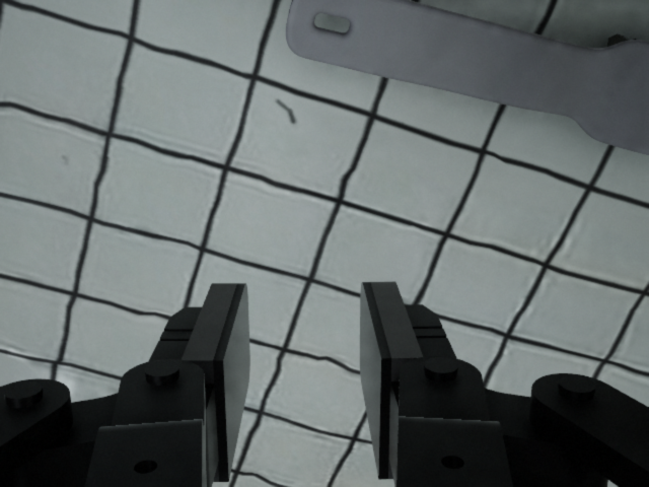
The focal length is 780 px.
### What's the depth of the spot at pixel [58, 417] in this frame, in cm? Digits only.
10.6

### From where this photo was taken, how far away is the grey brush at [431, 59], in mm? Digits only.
249

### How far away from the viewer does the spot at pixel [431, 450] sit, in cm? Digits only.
8.7

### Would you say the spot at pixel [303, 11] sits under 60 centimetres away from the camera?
yep

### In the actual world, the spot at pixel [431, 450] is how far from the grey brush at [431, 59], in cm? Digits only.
18.3

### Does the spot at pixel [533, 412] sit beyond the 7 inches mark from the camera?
nope

